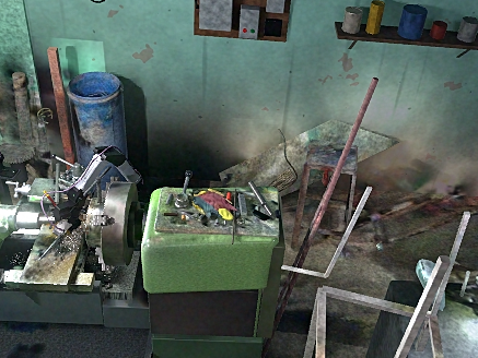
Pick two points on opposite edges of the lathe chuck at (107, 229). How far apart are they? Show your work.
True span: about 43.5 cm
Endpoints: (105, 270), (111, 176)
Span in the image = sqrt((111 - 105)^2 + (270 - 176)^2) = 94 px
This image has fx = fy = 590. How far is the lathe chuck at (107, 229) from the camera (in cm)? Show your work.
Depth = focal length * true span / span in the image = 590 * 43.5 / 94 = 273.0 cm
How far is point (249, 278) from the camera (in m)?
2.691
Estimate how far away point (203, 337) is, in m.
2.958
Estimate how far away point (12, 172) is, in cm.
314.4
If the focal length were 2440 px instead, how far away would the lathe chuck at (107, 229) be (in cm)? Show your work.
Depth = focal length * true span / span in the image = 2440 * 43.5 / 94 = 1129.1 cm
